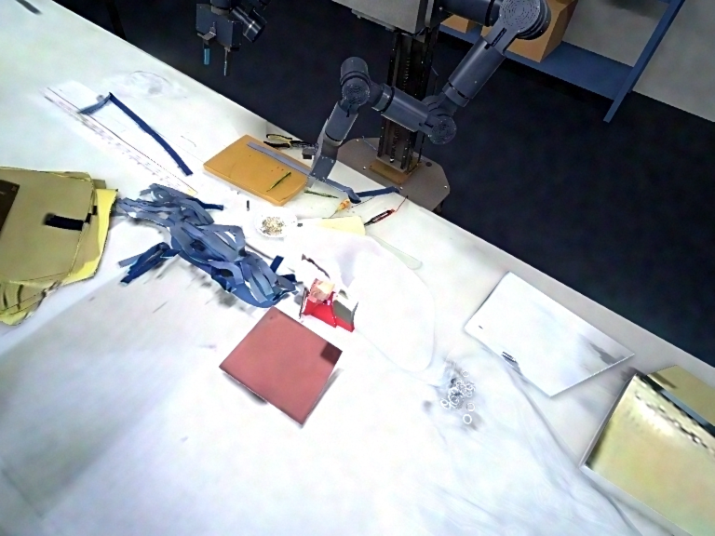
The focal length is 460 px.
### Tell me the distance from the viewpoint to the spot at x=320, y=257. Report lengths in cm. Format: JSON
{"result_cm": 109.0}

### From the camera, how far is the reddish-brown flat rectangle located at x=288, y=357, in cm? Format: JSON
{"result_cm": 99.3}

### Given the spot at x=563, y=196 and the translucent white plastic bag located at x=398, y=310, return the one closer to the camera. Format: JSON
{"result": "translucent white plastic bag located at x=398, y=310"}

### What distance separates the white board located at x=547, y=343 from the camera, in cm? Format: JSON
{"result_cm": 105.8}

